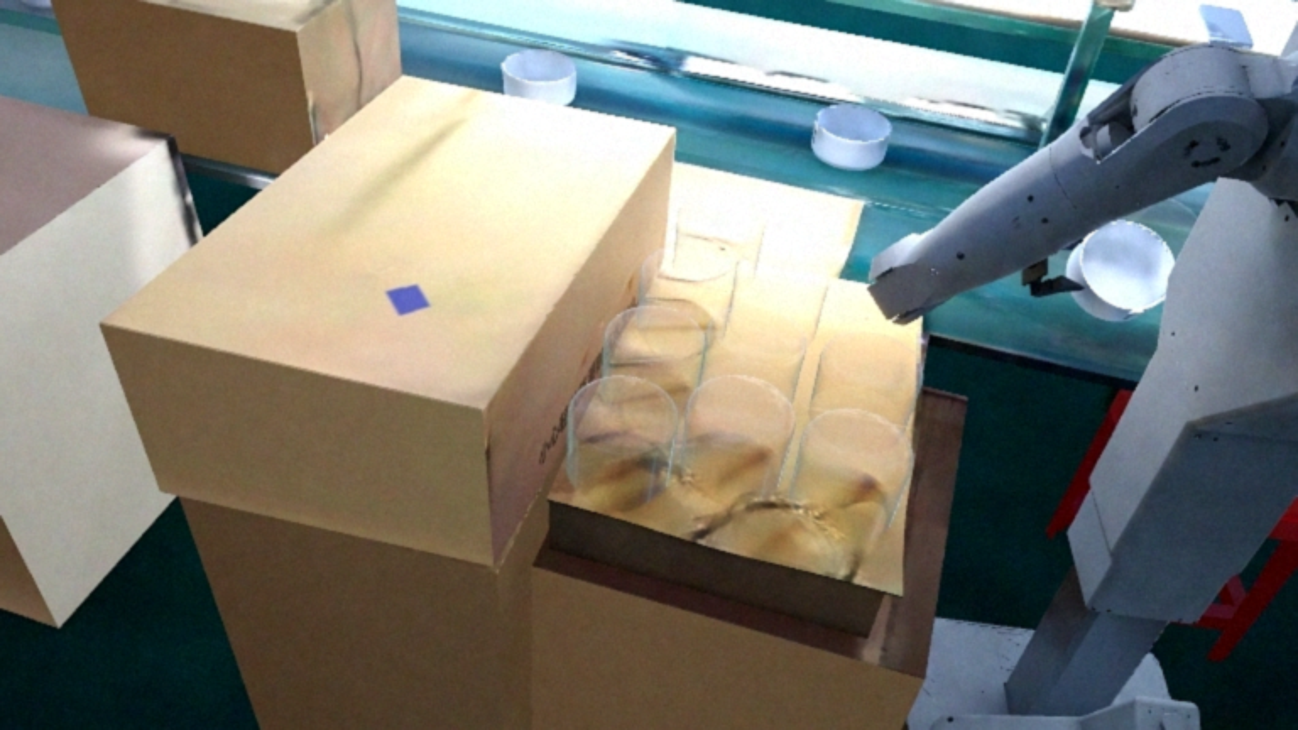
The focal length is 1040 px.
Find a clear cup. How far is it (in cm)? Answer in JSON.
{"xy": [737, 409], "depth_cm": 150.4}
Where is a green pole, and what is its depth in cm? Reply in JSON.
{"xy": [1055, 124], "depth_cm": 201.0}
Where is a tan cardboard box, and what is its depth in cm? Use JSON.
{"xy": [347, 409], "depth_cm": 130.0}
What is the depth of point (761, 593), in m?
1.535
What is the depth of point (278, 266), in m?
1.418
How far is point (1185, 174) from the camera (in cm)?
109.8
